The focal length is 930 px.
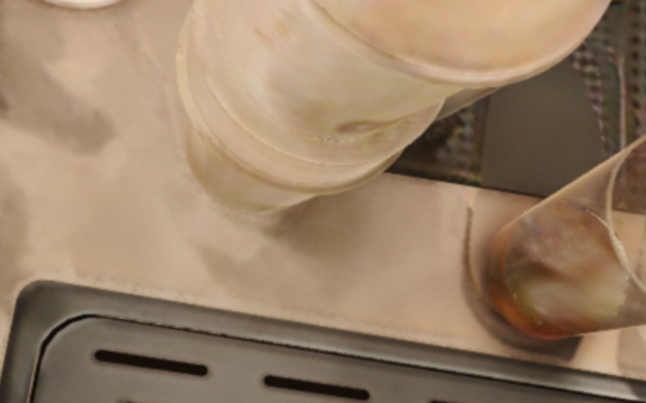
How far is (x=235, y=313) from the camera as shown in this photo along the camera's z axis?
0.371 metres

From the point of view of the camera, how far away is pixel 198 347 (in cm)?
36.4

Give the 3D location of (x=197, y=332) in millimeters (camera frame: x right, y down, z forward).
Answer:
(-50, 52, 369)

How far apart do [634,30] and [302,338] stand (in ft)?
0.747

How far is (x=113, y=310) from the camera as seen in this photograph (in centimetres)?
35.8

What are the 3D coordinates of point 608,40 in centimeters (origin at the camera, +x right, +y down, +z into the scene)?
(13.7, -7.7, 45.3)

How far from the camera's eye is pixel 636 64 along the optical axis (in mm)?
454

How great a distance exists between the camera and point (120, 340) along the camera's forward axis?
35.7 centimetres

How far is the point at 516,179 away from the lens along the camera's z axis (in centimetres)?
41.9

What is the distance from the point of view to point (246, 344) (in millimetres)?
370

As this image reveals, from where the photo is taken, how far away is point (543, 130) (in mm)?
430

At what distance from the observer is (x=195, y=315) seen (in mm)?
367

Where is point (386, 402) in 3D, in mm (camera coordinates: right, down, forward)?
(26, 83, 379)
